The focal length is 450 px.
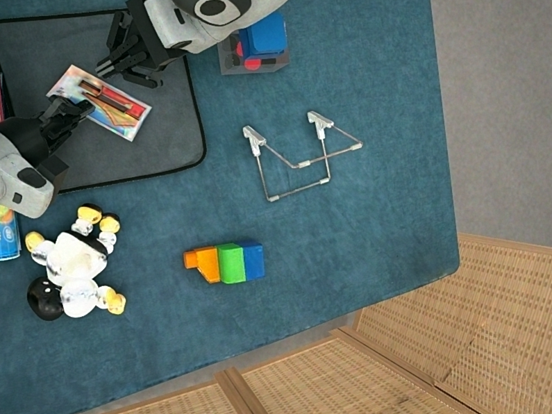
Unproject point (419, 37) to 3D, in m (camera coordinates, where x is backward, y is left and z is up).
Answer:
(-1.015, -0.323, 0.381)

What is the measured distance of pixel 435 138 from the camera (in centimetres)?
105.0

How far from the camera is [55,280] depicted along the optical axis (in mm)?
723

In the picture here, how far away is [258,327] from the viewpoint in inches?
36.08

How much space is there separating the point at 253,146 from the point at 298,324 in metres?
0.381

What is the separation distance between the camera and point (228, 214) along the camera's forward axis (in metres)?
0.877

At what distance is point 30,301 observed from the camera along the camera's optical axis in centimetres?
72.5

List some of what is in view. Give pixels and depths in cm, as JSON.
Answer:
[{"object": "orange toy block", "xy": [206, 260], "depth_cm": 83.5}, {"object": "wire stand", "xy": [323, 121], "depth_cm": 88.6}, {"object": "picture card", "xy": [123, 105], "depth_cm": 77.2}]

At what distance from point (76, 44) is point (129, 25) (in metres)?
0.111

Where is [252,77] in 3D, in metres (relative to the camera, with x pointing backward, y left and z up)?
(-0.877, 0.045, 0.250)

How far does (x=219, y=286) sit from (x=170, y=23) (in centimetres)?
48.6

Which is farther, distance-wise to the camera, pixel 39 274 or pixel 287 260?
pixel 287 260

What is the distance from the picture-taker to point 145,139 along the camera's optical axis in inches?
31.72

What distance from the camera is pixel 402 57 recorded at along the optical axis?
1.001 metres

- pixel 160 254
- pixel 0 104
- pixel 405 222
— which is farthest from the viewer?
pixel 405 222

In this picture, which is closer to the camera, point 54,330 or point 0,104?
point 0,104

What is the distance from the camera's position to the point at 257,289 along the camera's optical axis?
2.987 feet

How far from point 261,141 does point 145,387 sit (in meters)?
0.502
